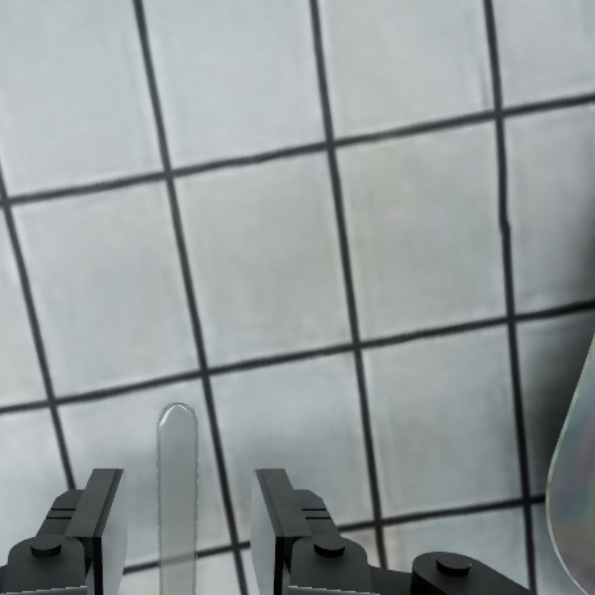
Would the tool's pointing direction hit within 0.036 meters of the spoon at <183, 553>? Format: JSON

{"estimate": true}

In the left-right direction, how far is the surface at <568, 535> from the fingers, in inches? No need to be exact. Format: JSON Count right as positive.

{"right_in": 4}

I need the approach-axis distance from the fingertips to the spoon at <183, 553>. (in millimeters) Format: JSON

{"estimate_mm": 20}

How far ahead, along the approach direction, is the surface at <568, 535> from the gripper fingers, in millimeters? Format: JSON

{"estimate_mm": 8}

